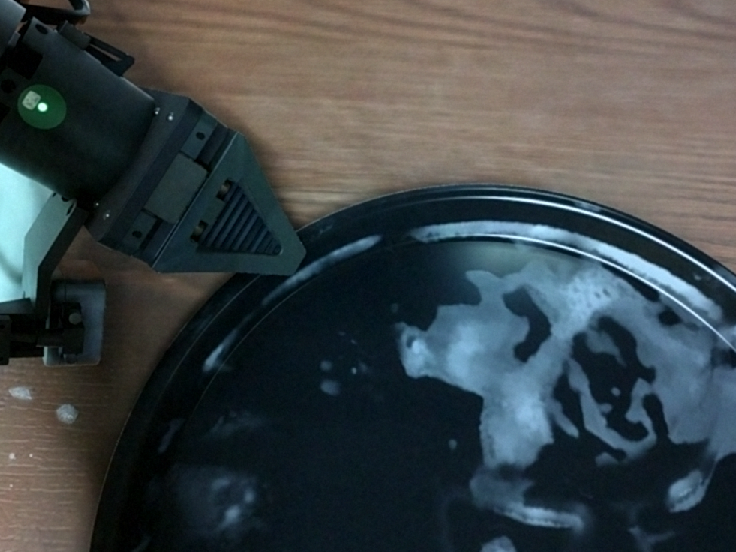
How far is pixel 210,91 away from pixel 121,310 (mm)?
154
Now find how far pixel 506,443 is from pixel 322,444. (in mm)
89
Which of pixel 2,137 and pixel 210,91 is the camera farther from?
pixel 210,91
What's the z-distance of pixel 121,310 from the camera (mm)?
336
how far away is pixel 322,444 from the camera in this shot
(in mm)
306
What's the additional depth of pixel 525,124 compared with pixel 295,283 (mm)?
64
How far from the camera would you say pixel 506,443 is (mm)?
309
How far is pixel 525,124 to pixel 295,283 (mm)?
181
